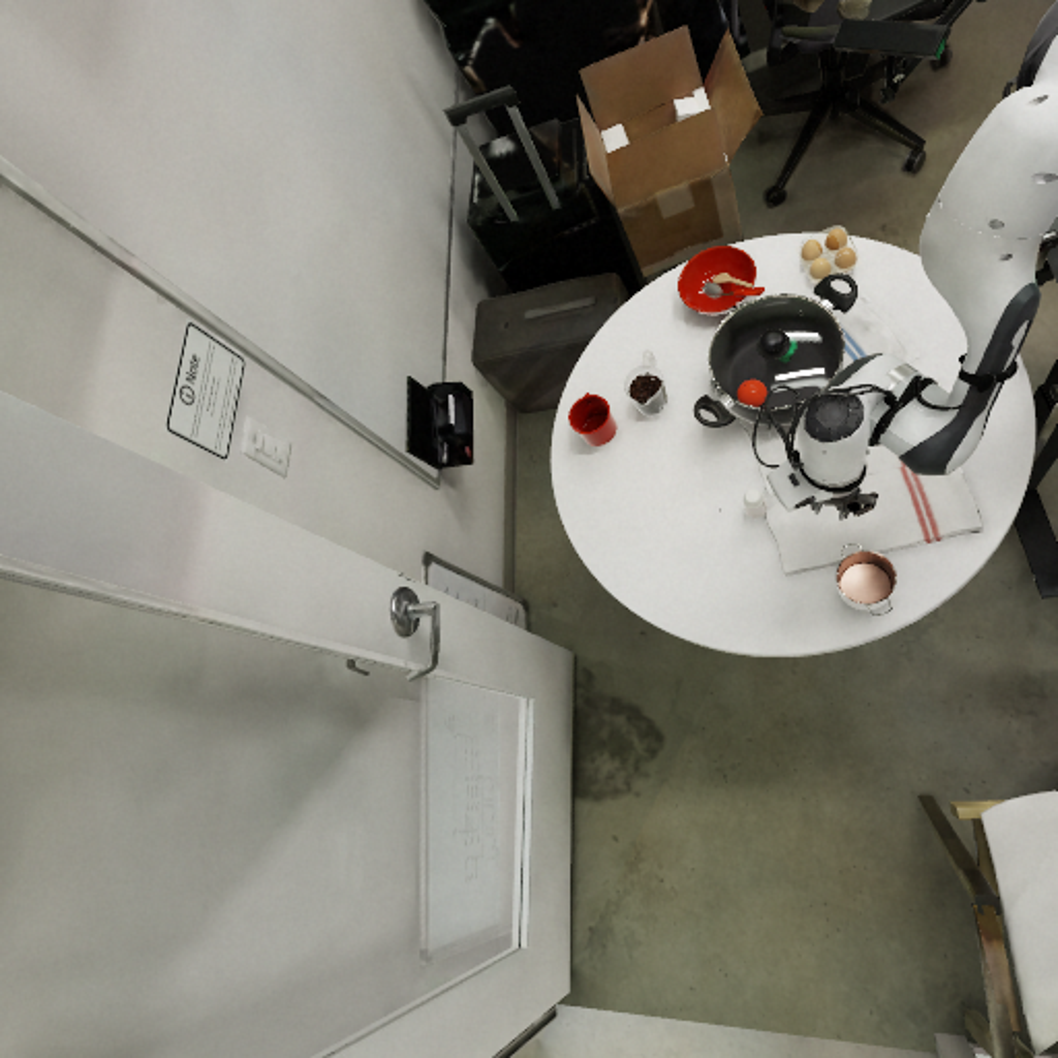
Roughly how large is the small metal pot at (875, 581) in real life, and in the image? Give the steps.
Real size ≈ 10.7 cm
Opposite edges: (858, 609), (872, 551)
Size in the image = √((872 − 858)² + (609 − 551)²) = 60 px
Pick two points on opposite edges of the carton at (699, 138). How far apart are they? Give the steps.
Real size ≈ 36.8 cm
Opposite edges: (595, 180), (762, 113)
Size in the image = √((762 − 595)² + (180 − 113)²) = 180 px
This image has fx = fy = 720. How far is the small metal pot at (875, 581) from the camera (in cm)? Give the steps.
Distance = focal length × real size / size in the image = 720 × 10.7 / 60 = 128.4 cm
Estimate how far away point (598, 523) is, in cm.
150.5
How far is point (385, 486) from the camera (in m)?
1.67
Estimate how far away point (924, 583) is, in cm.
124.4
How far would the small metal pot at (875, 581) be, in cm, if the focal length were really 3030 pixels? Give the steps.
Distance = focal length × real size / size in the image = 3030 × 10.7 / 60 = 540.3 cm
